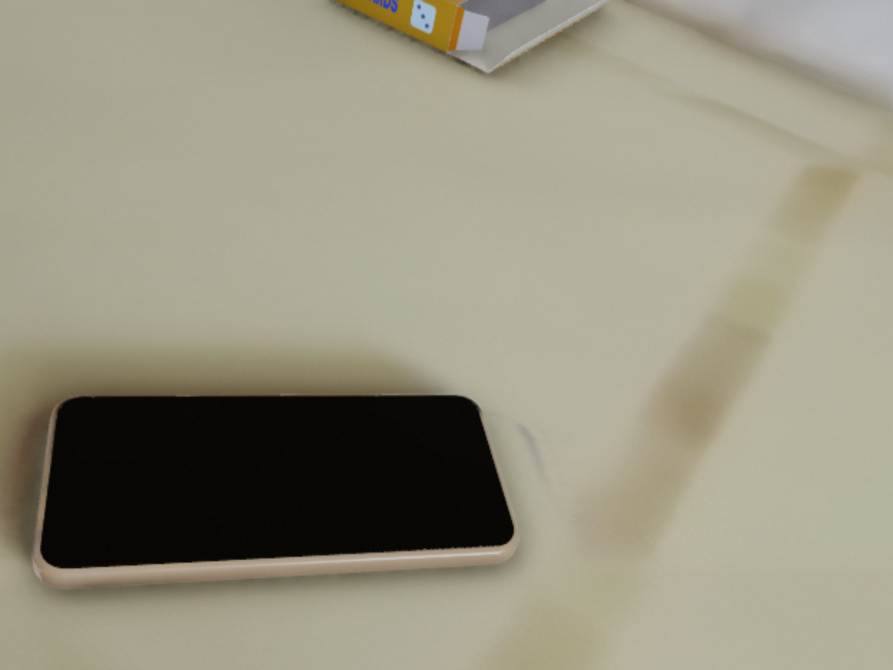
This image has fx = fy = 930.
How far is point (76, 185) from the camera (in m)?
0.457
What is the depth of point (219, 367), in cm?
38.7
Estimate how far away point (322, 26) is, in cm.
64.6
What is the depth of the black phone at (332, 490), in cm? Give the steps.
True size ≈ 16.5 cm
Opposite edges: (40, 491), (506, 490)
Size in pixels = √((506 - 40)² + (491 - 490)²) = 466 px
Depth = focal length · true size / size in pixels = 930 · 16.5 / 466 = 32.9 cm
